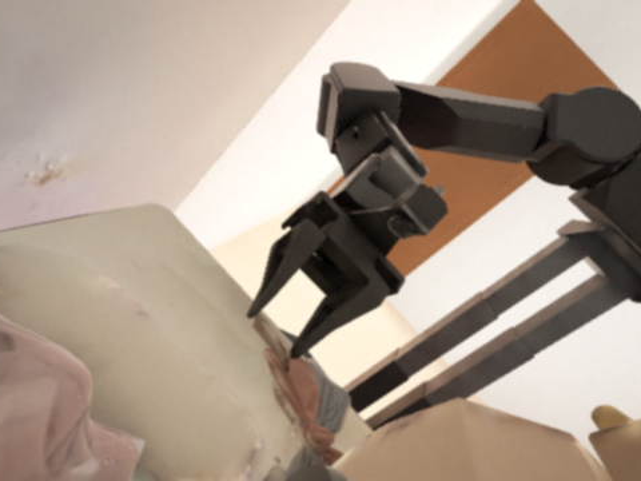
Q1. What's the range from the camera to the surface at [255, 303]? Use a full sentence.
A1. The z-distance from the camera to the surface at [255, 303] is 27 cm.

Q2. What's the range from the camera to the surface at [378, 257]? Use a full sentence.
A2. The z-distance from the camera to the surface at [378, 257] is 30 cm.

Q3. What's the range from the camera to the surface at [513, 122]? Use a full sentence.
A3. The z-distance from the camera to the surface at [513, 122] is 57 cm.

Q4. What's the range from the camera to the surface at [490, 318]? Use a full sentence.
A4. The z-distance from the camera to the surface at [490, 318] is 75 cm.

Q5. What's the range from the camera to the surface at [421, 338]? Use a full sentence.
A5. The z-distance from the camera to the surface at [421, 338] is 83 cm.

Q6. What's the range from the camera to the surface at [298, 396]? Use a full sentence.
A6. The z-distance from the camera to the surface at [298, 396] is 30 cm.

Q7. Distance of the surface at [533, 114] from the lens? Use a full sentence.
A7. The depth of the surface at [533, 114] is 57 cm.

